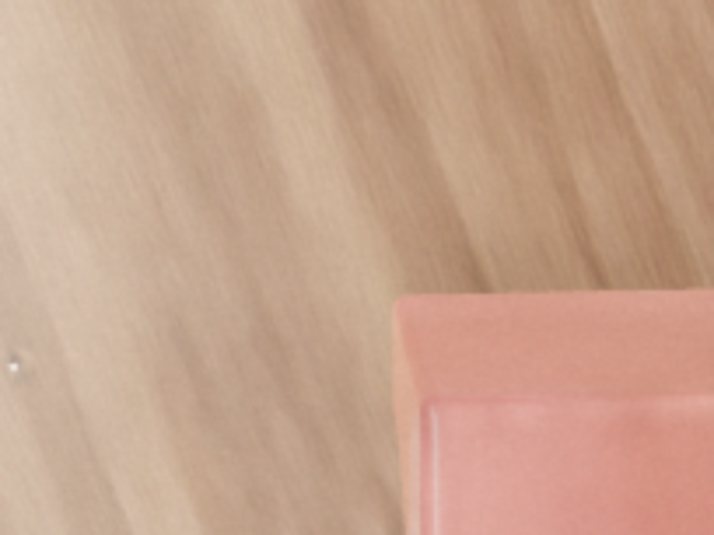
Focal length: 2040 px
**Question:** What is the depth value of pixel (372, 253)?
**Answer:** Pixel (372, 253) sits about 0.208 m away.

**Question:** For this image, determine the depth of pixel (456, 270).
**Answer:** Depth: 0.209 m.

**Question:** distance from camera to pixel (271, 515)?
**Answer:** That's 0.214 m.

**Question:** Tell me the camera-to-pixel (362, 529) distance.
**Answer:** It's roughly 0.215 m from the lens.

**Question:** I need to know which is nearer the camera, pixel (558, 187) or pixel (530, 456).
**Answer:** Pixel (530, 456) sits closer.

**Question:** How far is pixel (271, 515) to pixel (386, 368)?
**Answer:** Looks like 0.020 m.

